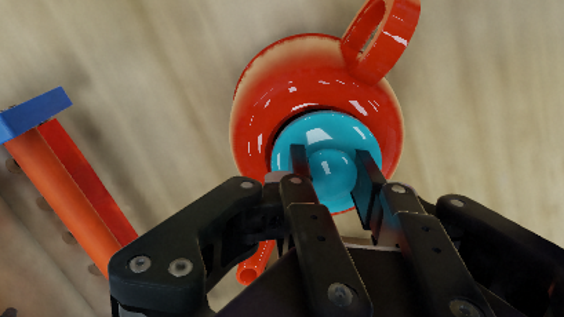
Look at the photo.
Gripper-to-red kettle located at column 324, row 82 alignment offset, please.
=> 3 millimetres left and 39 millimetres up
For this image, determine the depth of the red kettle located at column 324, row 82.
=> around 168 millimetres
